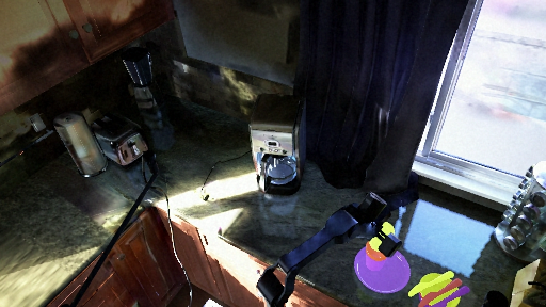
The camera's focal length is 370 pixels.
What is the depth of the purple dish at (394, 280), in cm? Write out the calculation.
True span ≈ 18.3 cm
Edges: (355, 268), (410, 273)
Apparent span = √((410 − 355)² + (273 − 268)²) = 55 px
Distance from the camera = focal length × true span / apparent span = 370 × 18.3 / 55 = 123.1 cm
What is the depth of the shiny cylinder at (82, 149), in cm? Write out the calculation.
True span ≈ 29.7 cm
Edges: (64, 112), (94, 172)
Apparent span = √((94 − 64)² + (172 − 112)²) = 67 px
Distance from the camera = focal length × true span / apparent span = 370 × 29.7 / 67 = 164.0 cm
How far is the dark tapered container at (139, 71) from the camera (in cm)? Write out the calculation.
True span ≈ 11.1 cm
Edges: (130, 74), (151, 68)
Apparent span = √((151 − 130)² + (74 − 68)²) = 22 px
Distance from the camera = focal length × true span / apparent span = 370 × 11.1 / 22 = 186.7 cm
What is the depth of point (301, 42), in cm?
140.0
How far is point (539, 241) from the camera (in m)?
1.235
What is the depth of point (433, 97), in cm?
123.5
